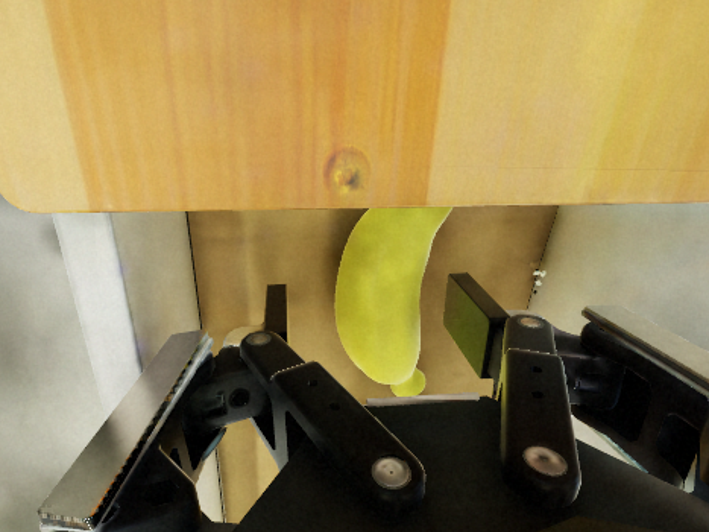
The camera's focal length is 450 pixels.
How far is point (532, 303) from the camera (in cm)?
20.9
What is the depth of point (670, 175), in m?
0.080
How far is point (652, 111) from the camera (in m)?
0.075
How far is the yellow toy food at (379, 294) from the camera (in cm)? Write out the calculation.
Actual span ≈ 3.0 cm
Edges: (335, 288), (418, 300)
Span in pixels = √((418 - 335)² + (300 - 288)²) = 84 px
Depth = focal length · actual span / span in pixels = 450 · 3.0 / 84 = 16.1 cm
